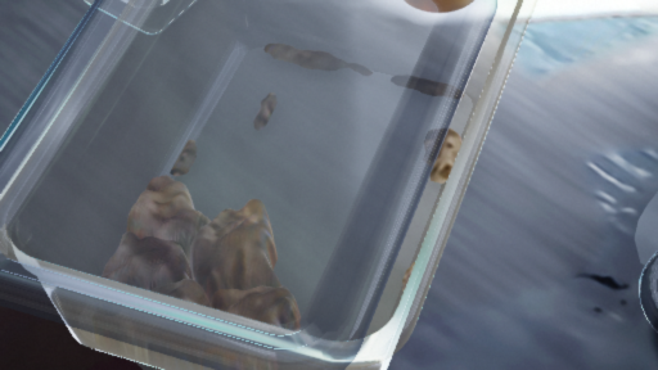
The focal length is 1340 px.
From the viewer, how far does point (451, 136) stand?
0.683 meters

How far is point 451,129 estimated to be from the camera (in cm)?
69.0

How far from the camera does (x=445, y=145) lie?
2.221 feet

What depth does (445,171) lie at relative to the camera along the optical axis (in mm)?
669

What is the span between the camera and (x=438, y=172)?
0.668 m
